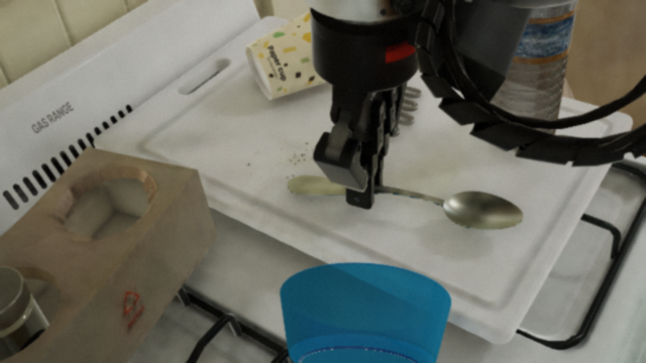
The distance between the lens and the point at x=140, y=336 is 19.4 inches.
From the lens, the metal spoon at x=462, y=208 is about 20.6 inches away.
Of the point at x=608, y=51 and the point at x=529, y=222, the lower depth value goes to the point at x=529, y=222.
The distance between the lens and the stove grate at x=241, y=327 is 20.9 inches.
The offset in depth of the point at x=205, y=1 relative to the point at x=303, y=233 is 9.1 inches.
From where the picture was taken, the point at x=32, y=198 is about 24.9 inches away.
The picture puts the point at x=562, y=192 at a depth of 21.8 inches.
Measured in 3D, the distance from the point at x=529, y=222 to the point at x=205, y=1 is 17.9 inches.
